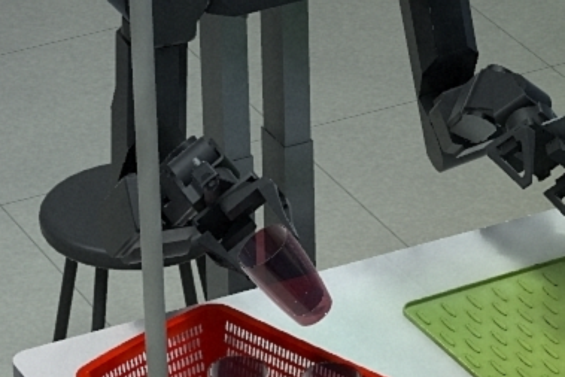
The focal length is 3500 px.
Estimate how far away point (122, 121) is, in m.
4.689
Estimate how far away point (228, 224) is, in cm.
445.6
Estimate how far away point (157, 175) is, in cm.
386.0
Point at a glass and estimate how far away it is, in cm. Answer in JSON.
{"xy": [272, 273], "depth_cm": 437.1}
